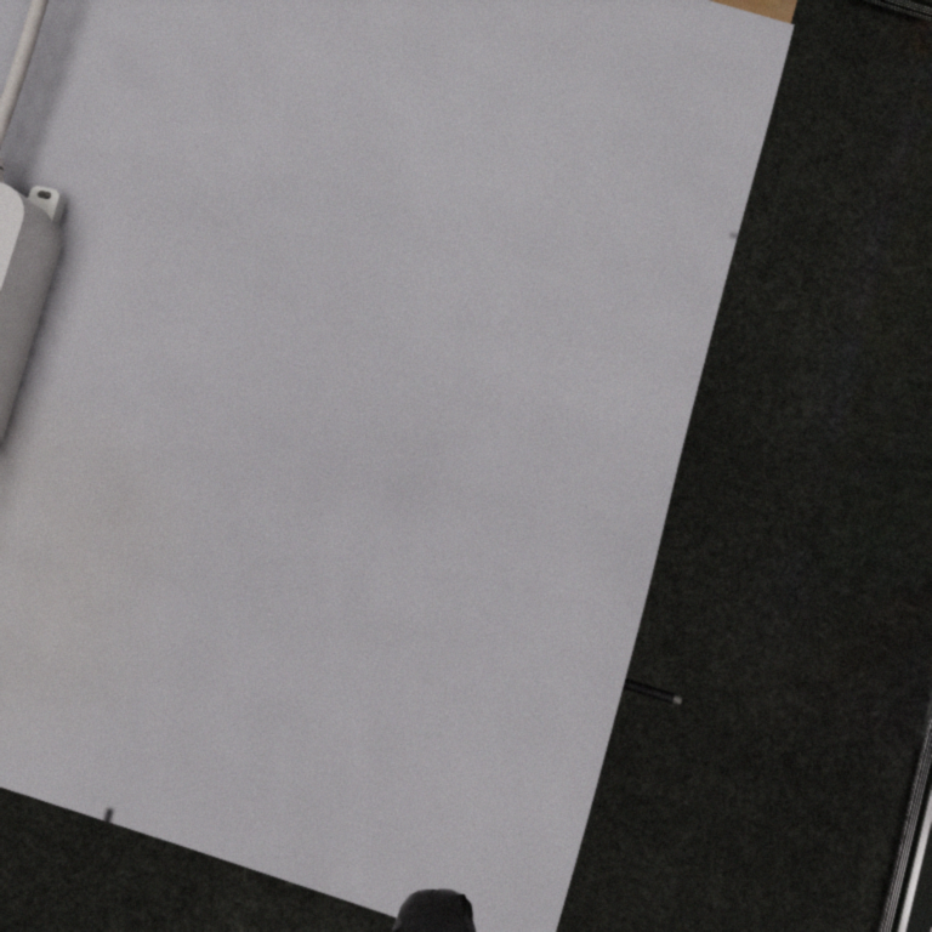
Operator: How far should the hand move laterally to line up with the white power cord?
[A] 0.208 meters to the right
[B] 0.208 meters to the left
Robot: [B]
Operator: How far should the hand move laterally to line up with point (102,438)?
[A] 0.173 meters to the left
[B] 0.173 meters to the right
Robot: [A]
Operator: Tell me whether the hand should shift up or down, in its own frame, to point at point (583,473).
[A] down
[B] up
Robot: [A]
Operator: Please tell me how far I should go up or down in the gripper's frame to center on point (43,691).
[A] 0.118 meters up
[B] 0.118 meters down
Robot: [B]
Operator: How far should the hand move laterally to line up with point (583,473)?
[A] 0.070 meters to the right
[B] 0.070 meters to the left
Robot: [A]
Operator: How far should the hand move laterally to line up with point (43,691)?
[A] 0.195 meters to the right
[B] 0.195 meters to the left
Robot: [B]
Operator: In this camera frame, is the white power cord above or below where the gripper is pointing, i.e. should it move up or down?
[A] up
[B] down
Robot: [A]
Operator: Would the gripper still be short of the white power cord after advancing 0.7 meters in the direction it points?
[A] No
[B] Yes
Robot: [A]
